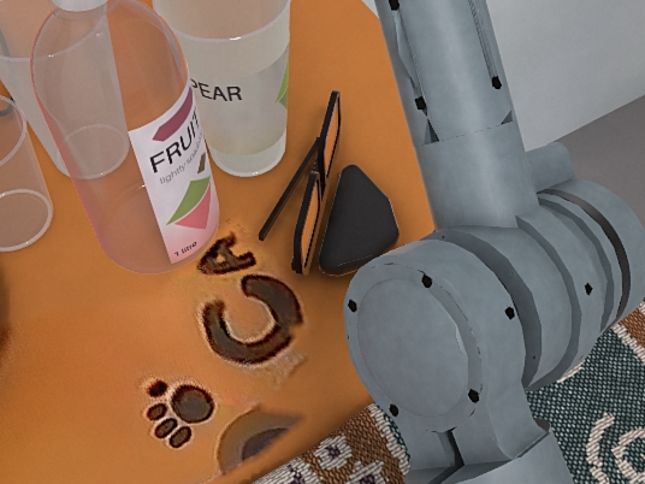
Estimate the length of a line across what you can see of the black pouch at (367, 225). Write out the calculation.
Physical size ≈ 5.0 cm
Edge pixels: (329, 216), (399, 234)
Size in the image = √((399 - 329)² + (234 - 216)²) = 72 px
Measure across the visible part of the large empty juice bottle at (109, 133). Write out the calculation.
Physical size ≈ 8.0 cm
Edge pixels: (57, 147), (197, 111)
Size in the image = √((197 - 57)² + (147 - 111)²) = 145 px
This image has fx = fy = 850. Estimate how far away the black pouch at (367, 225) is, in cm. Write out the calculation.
Distance = focal length × physical size / size in the image = 850 × 5.0 / 72 = 59.0 cm
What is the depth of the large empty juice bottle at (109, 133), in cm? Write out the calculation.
Distance = focal length × physical size / size in the image = 850 × 8.0 / 145 = 46.9 cm
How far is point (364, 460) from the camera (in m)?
0.466
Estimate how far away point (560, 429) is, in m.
0.485
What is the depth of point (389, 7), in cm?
24.3
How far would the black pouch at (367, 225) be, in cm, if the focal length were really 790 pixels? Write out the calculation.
Distance = focal length × physical size / size in the image = 790 × 5.0 / 72 = 54.9 cm
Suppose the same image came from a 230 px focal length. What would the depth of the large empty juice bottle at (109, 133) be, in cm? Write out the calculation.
Distance = focal length × physical size / size in the image = 230 × 8.0 / 145 = 12.7 cm
